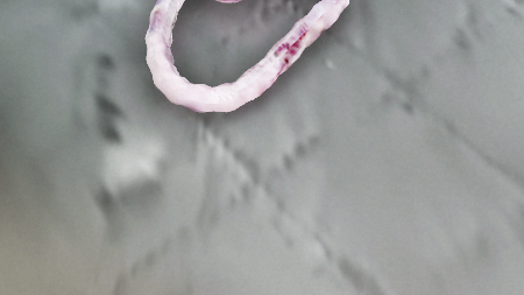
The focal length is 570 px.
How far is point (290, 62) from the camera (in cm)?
17.5
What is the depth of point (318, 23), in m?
0.18
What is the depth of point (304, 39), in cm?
17.5
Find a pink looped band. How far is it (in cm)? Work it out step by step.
Location: (224, 98)
Edge pixels: (145, 38), (316, 38)
Apparent span = 316 - 145 = 171 px
Actual span ≈ 5.3 cm
Distance from the camera = focal length * actual span / apparent span = 570 * 5.3 / 171 = 17.7 cm
